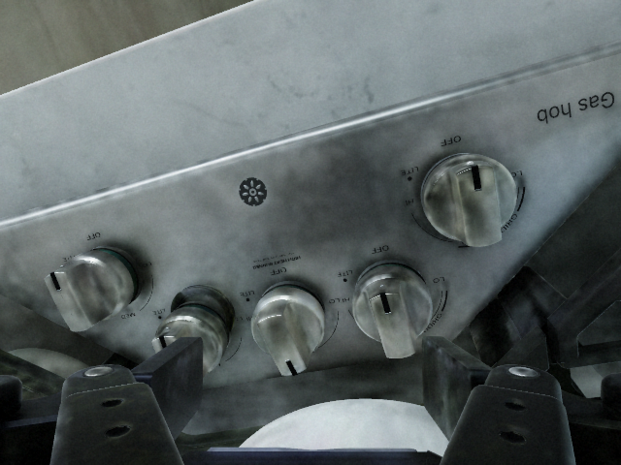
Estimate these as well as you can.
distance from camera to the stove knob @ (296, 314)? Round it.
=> Approx. 21 cm
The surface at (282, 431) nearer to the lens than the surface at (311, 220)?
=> Yes
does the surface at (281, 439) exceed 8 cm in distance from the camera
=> Yes
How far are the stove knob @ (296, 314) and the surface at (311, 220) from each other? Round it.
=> Approx. 5 cm
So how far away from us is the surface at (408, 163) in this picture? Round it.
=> Approx. 20 cm
